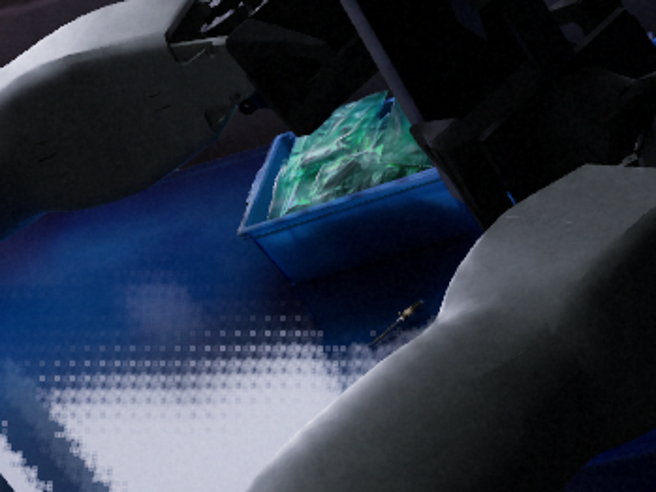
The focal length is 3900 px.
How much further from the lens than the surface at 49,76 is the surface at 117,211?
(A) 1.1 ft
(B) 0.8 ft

(A) 1.1 ft

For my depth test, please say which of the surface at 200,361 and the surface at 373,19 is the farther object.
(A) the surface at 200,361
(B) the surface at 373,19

(A) the surface at 200,361

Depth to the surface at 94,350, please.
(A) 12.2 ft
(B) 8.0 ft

(B) 8.0 ft

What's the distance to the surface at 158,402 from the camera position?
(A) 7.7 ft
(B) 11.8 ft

(A) 7.7 ft

